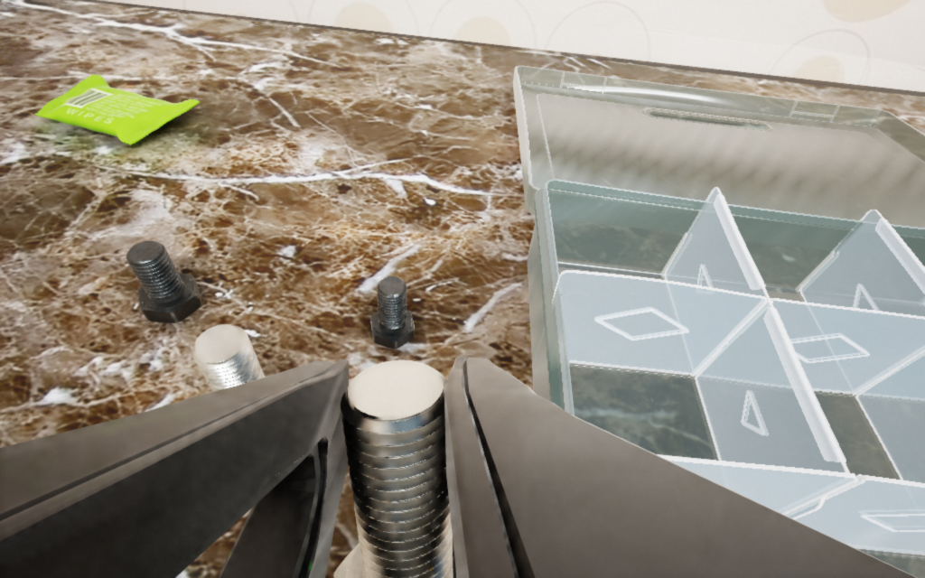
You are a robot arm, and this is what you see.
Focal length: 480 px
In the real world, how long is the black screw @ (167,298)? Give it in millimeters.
Maybe 36 millimetres.

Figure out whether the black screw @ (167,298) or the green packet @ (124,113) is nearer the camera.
The black screw is closer.

